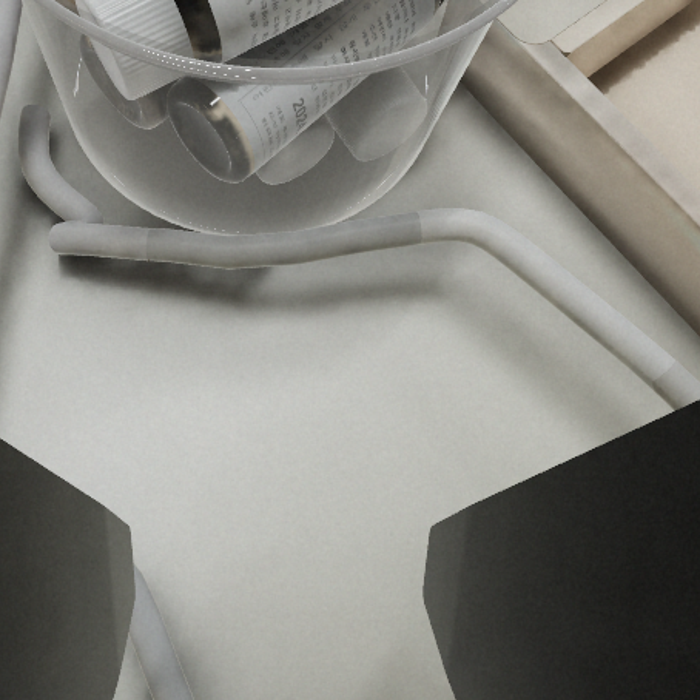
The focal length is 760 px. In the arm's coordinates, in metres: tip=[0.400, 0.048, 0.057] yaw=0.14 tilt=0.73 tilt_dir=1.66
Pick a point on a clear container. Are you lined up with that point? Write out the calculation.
Clear container: pixel (296, 119)
Where the gripper would land if lowered vertically: (252, 581)
Offset right in the image: about 0.005 m
Offset up in the image: about 0.077 m
Image right, in the arm's axes = (cos(yaw), sin(yaw)) = (cos(0.14), sin(0.14)) = (0.990, 0.140)
Image up, in the arm's axes = (-sin(yaw), cos(yaw)) = (-0.140, 0.990)
Move = offset right * image right + offset up * image up = 0.005 * (0.990, 0.140) + 0.077 * (-0.140, 0.990) = (-0.006, 0.077) m
Target = tip + move = (0.400, 0.048) + (-0.006, 0.077) = (0.394, 0.125) m
Length of the move = sqrt((-0.006)^2 + 0.077^2) = 0.077 m
Lined up (within 0.02 m)? 0.077 >= 0.02, so no
